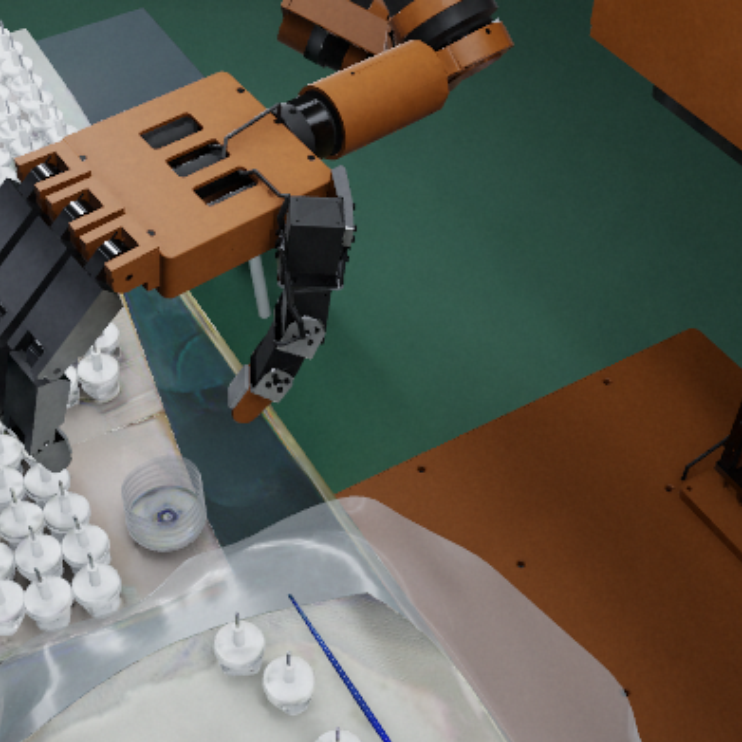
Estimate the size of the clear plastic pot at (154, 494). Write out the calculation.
True span: about 7.3 cm
Edge pixels: (156, 457), (171, 550)
Span in the image = sqrt((171 - 156)^2 + (550 - 457)^2) = 94 px
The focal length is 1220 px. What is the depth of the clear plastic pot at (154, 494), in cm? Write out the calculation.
Depth = focal length * true span / span in the image = 1220 * 7.3 / 94 = 94.7 cm
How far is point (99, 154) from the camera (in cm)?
72.4
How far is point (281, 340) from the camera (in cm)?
74.0
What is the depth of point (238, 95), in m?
0.765
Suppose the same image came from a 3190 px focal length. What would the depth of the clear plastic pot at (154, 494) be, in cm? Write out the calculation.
Depth = focal length * true span / span in the image = 3190 * 7.3 / 94 = 247.7 cm
